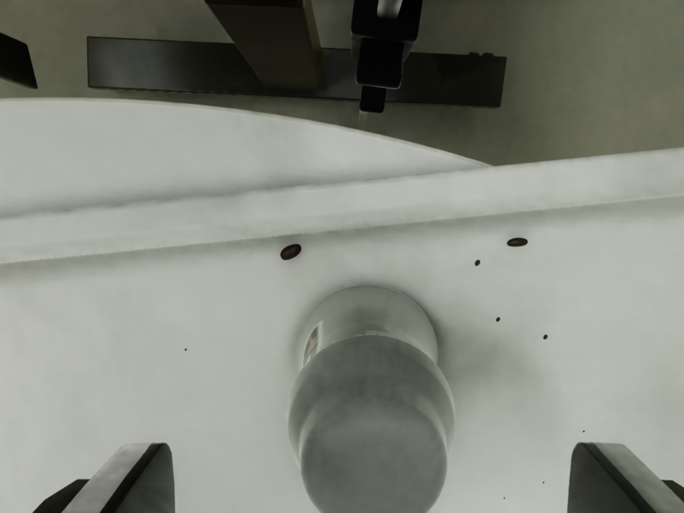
3D distance between the grey shaker at 380,425 and point 277,222: 6 centimeters
distance camera to the grey shaker at 380,425: 10 centimeters
closer one (point 72,174, point 277,222): point 277,222
farthest of point 421,492 and point 622,214: point 622,214
camera depth of point 54,499: 7 centimeters
point 236,181 distance from lens: 17 centimeters
point 624,32 z-depth: 84 centimeters
